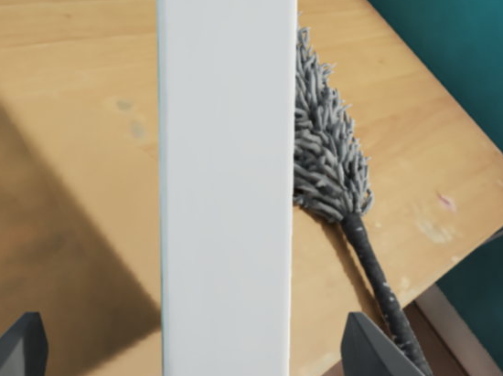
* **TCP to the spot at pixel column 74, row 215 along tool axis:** 274 mm
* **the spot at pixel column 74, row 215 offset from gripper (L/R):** left: 114 mm
